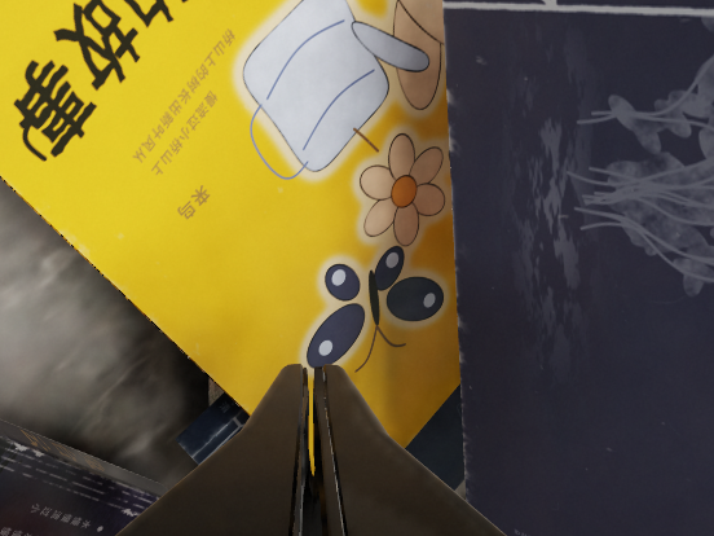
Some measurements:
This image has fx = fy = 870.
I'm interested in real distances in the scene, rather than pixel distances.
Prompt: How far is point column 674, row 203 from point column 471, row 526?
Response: Somewhere around 2.8 inches.

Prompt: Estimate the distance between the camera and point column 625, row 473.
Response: Close to 6.2 inches.

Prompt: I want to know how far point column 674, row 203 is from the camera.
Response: About 5.2 inches from the camera.

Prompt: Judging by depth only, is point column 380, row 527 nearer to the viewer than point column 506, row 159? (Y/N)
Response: Y

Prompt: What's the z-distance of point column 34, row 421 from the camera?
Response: Point column 34, row 421 sits about 8.7 inches away.

